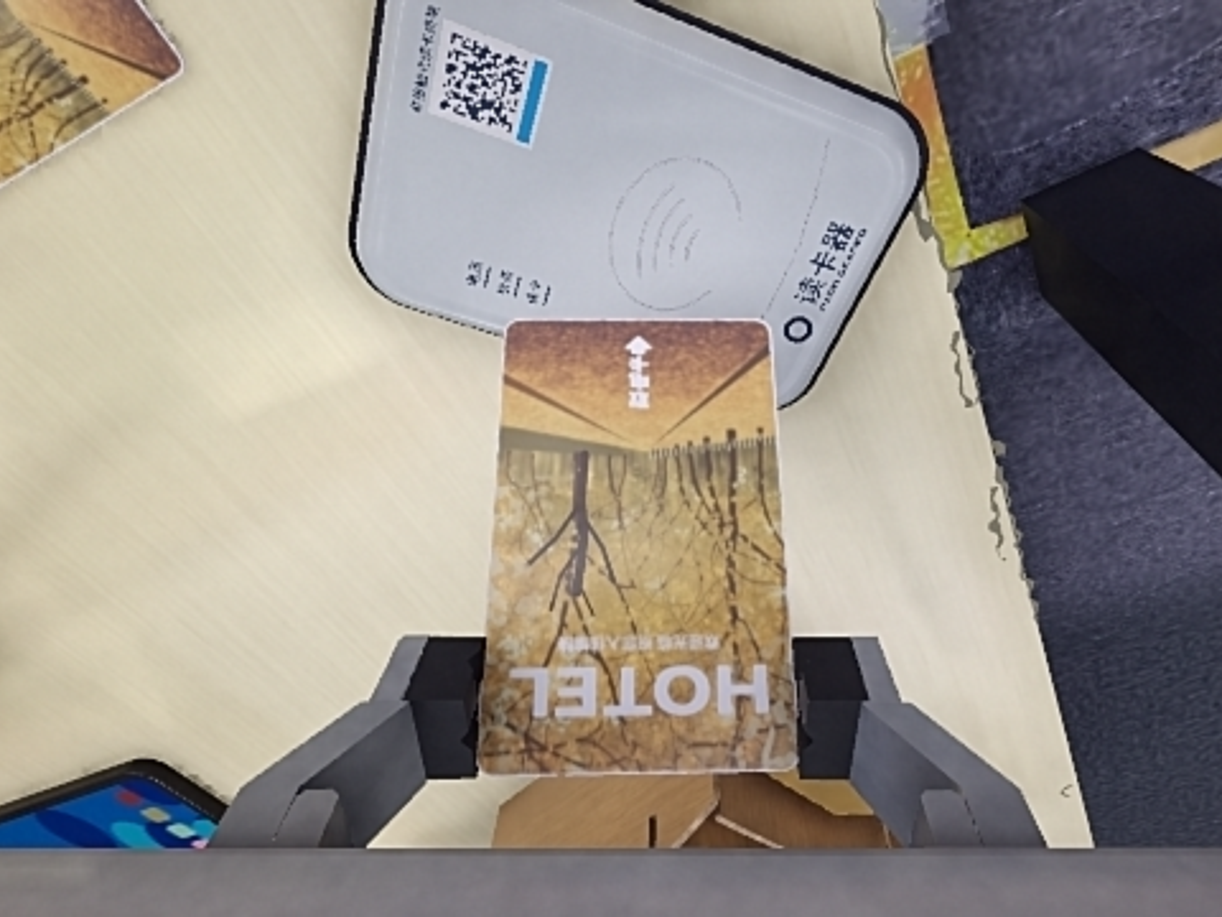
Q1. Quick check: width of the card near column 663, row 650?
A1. Approximately 0.054 meters.

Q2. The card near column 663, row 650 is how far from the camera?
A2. It's about 0.131 meters away.

